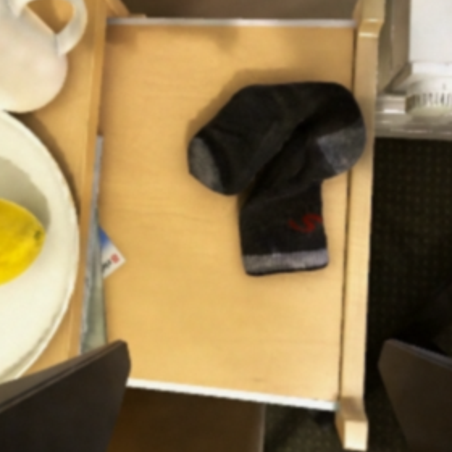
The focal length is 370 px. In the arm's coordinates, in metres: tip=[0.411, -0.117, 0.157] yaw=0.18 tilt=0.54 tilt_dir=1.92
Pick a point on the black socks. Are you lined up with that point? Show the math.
Black socks: pixel (292, 186)
Where the gripper would land: (267, 248)
Offset right in the image ≈ 0.021 m
Offset up in the image ≈ 0.054 m
Image right, in the arm's axes = (cos(yaw), sin(yaw)) = (cos(0.18), sin(0.18)) = (0.984, 0.179)
Image up, in the arm's axes = (-sin(yaw), cos(yaw)) = (-0.179, 0.984)
Move = offset right × image right + offset up × image up = 0.021 × (0.984, 0.179) + 0.054 × (-0.179, 0.984) = (0.011, 0.057) m
Goal = tip + move = (0.411, -0.117) + (0.011, 0.057) = (0.422, -0.060) m
Length of the move = √(0.011² + 0.057²) = 0.058 m
Lined up (within 0.02 m)? 0.058 ≥ 0.02, so no
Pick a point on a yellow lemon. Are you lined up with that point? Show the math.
Yellow lemon: pixel (8, 236)
Where the gripper would land: (267, 248)
Offset right in the image ≈ -0.183 m
Offset up in the image ≈ 0.018 m
Image right, in the arm's axes = (cos(yaw), sin(yaw)) = (cos(0.18), sin(0.18)) = (0.984, 0.179)
Image up, in the arm's axes = (-sin(yaw), cos(yaw)) = (-0.179, 0.984)
Move = offset right × image right + offset up × image up = -0.183 × (0.984, 0.179) + 0.018 × (-0.179, 0.984) = (-0.183, -0.015) m
Goal = tip + move = (0.411, -0.117) + (-0.183, -0.015) = (0.228, -0.132) m
Length of the move = √((-0.183)² + (-0.015)²) = 0.184 m
Lined up (within 0.02 m)? 0.184 ≥ 0.02, so no
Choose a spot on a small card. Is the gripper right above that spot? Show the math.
Small card: pixel (110, 259)
Where the gripper would land: (267, 248)
Offset right in the image ≈ -0.147 m
Offset up in the image ≈ -0.012 m
Image right, in the arm's axes = (cos(yaw), sin(yaw)) = (cos(0.18), sin(0.18)) = (0.984, 0.179)
Image up, in the arm's axes = (-sin(yaw), cos(yaw)) = (-0.179, 0.984)
Move = offset right × image right + offset up × image up = -0.147 × (0.984, 0.179) + (-0.012) × (-0.179, 0.984) = (-0.142, -0.038) m
Goal = tip + move = (0.411, -0.117) + (-0.142, -0.038) = (0.269, -0.155) m
Length of the move = √((-0.142)² + (-0.038)²) = 0.147 m
Lined up (within 0.02 m)? 0.147 ≥ 0.02, so no
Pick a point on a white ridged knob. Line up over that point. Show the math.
White ridged knob: pixel (443, 99)
Where the gripper would land: (267, 248)
Offset right in the image ≈ 0.198 m
Offset up in the image ≈ 0.156 m
Image right, in the arm's axes = (cos(yaw), sin(yaw)) = (cos(0.18), sin(0.18)) = (0.984, 0.179)
Image up, in the arm's axes = (-sin(yaw), cos(yaw)) = (-0.179, 0.984)
Move = offset right × image right + offset up × image up = 0.198 × (0.984, 0.179) + 0.156 × (-0.179, 0.984) = (0.167, 0.189) m
Goal = tip + move = (0.411, -0.117) + (0.167, 0.189) = (0.578, 0.072) m
Length of the move = √(0.167² + 0.189²) = 0.252 m
Lined up to begin with (within 0.02 m)? 0.252 ≥ 0.02, so no
